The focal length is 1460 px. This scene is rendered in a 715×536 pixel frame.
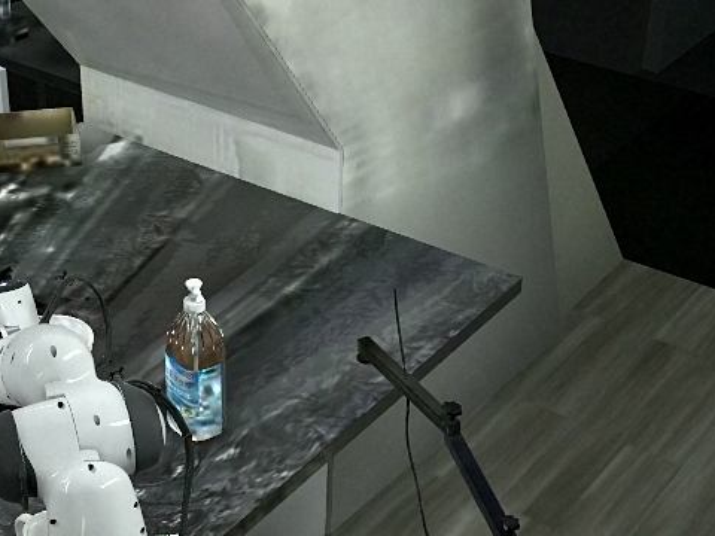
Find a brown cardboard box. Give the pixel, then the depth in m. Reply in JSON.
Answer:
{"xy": [18, 152], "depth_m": 3.501}

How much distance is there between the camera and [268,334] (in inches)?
115.73

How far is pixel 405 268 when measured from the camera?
10.454 feet

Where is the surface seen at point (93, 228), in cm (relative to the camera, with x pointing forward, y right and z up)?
(329.3, -59.7, 8.9)

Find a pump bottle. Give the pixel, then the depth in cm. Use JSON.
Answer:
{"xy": [203, 341], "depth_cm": 253.0}

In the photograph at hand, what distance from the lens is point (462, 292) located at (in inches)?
122.34

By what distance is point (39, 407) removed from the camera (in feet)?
5.529

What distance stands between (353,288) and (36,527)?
1038 millimetres

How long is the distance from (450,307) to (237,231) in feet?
1.824

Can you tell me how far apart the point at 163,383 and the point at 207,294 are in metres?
0.336

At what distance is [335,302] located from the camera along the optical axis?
305.3cm

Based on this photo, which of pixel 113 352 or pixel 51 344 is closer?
pixel 51 344

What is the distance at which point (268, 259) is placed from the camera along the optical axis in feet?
10.495

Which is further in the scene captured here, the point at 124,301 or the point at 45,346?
the point at 124,301

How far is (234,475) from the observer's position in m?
2.544

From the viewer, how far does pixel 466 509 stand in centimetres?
399.9

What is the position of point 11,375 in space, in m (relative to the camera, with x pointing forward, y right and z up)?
(1.754, -0.417, -0.130)

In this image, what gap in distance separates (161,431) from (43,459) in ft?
0.469

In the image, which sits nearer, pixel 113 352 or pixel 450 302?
pixel 113 352
